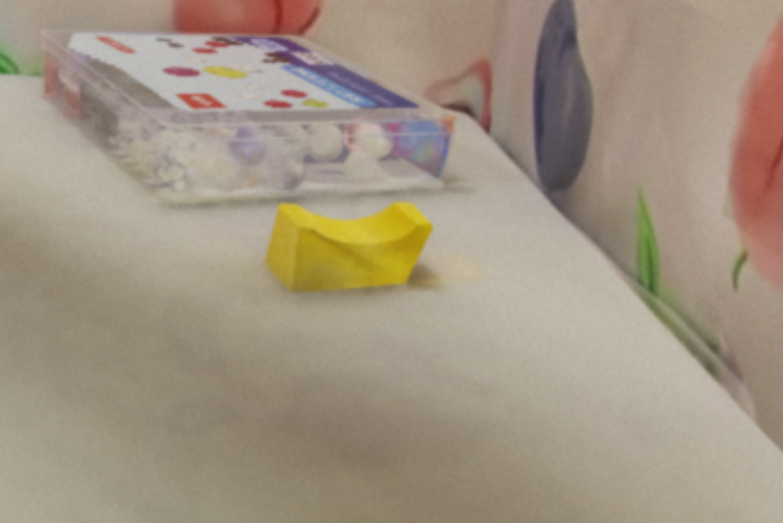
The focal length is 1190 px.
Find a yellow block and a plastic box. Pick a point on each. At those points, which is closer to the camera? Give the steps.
Yellow block: at (378, 253), depth ~ 48.7 cm
Plastic box: at (243, 106), depth ~ 57.7 cm
Comparison: 48.7 < 57.7
Closer to the camera: yellow block
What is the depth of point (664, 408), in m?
0.429
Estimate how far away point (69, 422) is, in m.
0.363
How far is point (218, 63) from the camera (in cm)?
65.2
